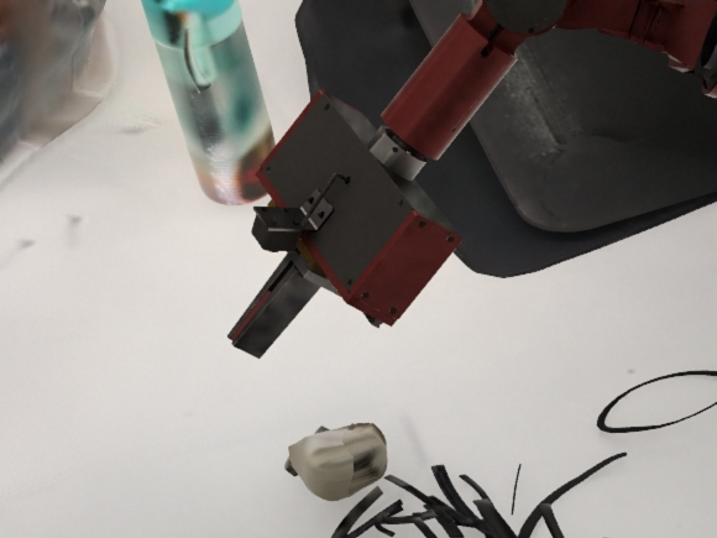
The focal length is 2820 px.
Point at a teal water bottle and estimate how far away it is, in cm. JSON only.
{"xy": [228, 177], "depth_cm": 227.0}
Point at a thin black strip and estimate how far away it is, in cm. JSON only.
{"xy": [551, 500], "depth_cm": 197.5}
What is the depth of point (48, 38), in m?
2.352
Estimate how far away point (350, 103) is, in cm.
235.2
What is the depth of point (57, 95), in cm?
242.2
